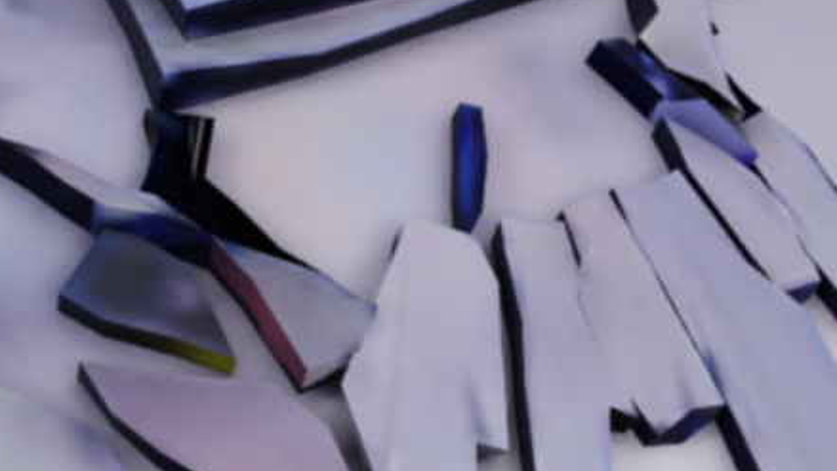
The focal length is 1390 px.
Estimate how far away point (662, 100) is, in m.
1.051
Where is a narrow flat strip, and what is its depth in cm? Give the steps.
Pixel: (635, 304)
Edge pixels: (565, 208), (690, 437)
Size in the image = sqrt((690 - 565)^2 + (437 - 208)^2) = 261 px
True size ≈ 17.9 cm
Distance from the camera = focal length * true size / size in the image = 1390 * 17.9 / 261 = 95.3 cm
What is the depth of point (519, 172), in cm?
100.3
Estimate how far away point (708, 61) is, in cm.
108.4
